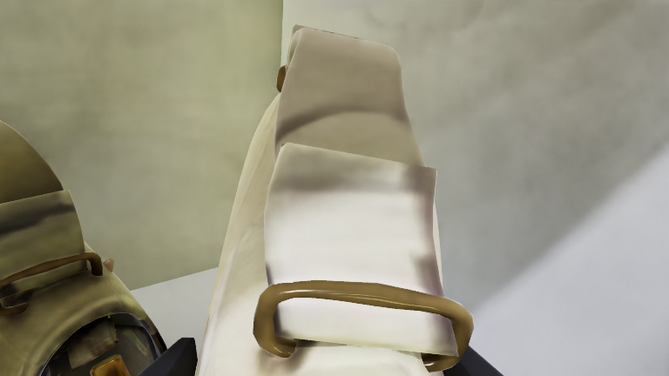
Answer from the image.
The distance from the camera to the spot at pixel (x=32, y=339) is 0.139 meters.
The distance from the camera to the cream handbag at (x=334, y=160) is 0.075 meters.
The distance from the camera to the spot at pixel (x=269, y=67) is 0.393 meters.
